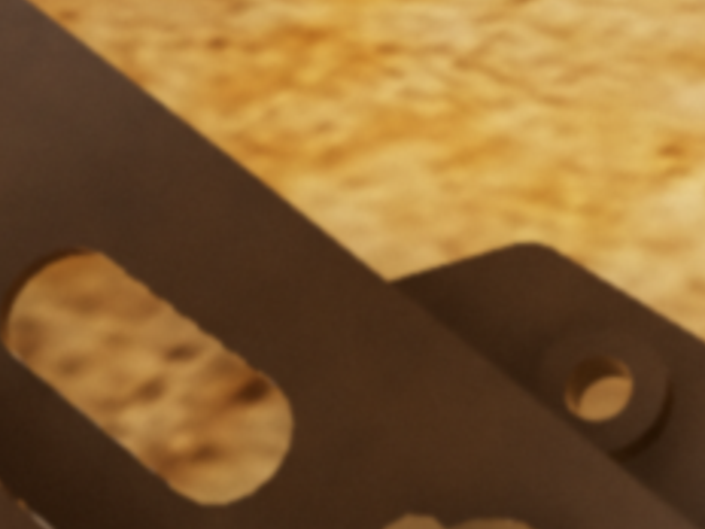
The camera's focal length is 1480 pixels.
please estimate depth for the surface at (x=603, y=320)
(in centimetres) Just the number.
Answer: 18.6
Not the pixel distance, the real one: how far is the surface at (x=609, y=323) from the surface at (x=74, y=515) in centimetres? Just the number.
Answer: 6.6
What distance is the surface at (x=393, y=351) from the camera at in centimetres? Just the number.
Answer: 17.2
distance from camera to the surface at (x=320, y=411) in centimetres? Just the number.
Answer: 17.2
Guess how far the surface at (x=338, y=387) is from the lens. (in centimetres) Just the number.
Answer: 17.2
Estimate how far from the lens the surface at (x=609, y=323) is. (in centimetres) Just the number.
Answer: 18.5
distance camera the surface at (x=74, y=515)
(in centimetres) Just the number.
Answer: 17.7
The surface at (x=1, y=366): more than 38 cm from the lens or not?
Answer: No.
